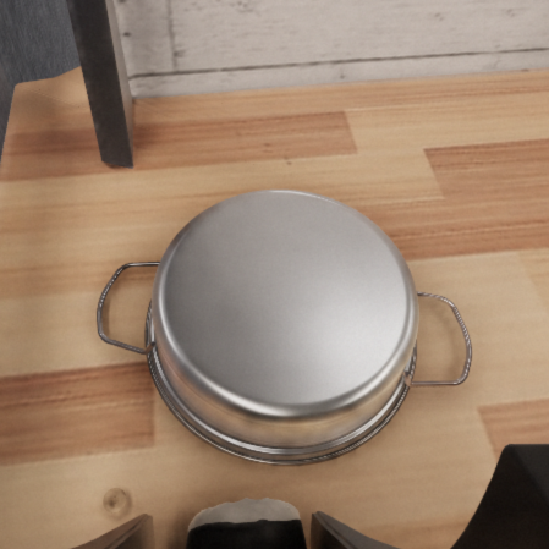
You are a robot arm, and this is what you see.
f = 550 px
From where the picture was taken, point (196, 506) is about seventeen centimetres away.
Between point (374, 97) and the silver metal pot at (228, 325), the greater distance from the camera belongs to point (374, 97).
distance from the silver metal pot at (228, 325) to point (443, 422) is roughly eight centimetres
In this image, the depth of point (443, 422) is roughly nineteen centimetres.
